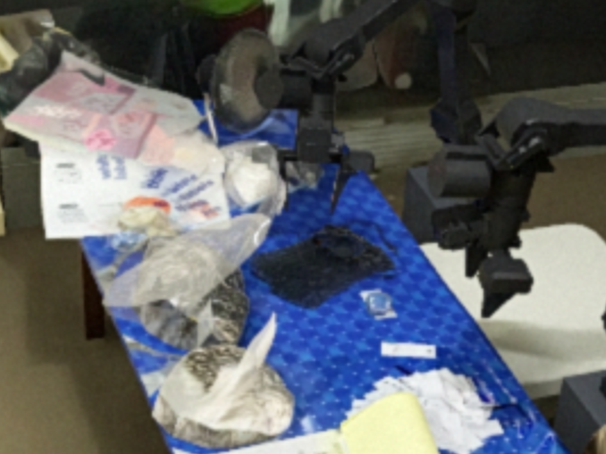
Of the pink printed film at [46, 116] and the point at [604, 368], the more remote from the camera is the pink printed film at [46, 116].
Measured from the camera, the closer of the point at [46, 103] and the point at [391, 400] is the point at [391, 400].
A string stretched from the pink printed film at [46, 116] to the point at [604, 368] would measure 1.05 m.
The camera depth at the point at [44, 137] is 2.46 m.
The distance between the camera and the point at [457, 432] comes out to 1.95 m.
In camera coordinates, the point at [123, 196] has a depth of 2.42 m.
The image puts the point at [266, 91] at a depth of 2.12 m.
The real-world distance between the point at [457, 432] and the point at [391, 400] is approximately 0.11 m.
